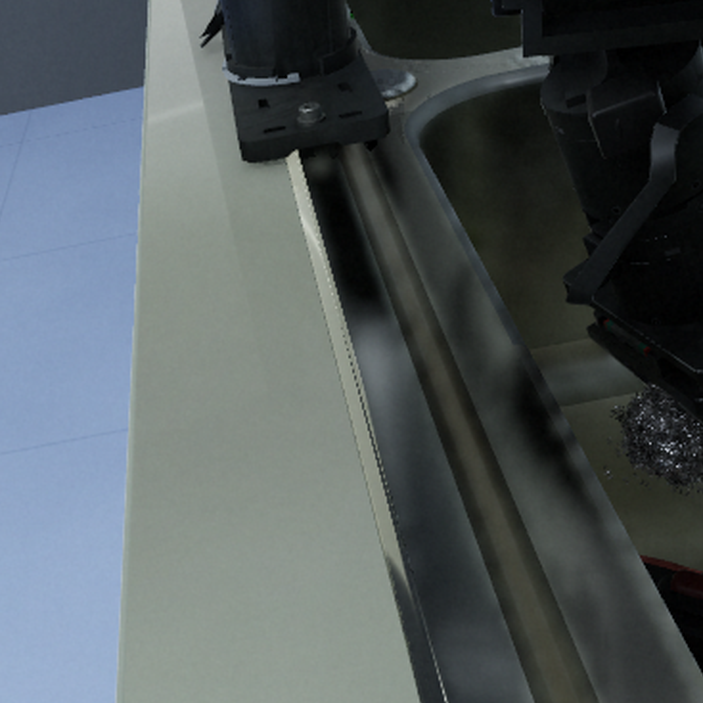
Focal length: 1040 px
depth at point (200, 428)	31.5 cm
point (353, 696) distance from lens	22.6 cm
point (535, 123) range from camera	57.1 cm
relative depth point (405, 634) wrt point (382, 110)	-24.0 cm
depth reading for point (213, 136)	51.3 cm
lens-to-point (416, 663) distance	22.9 cm
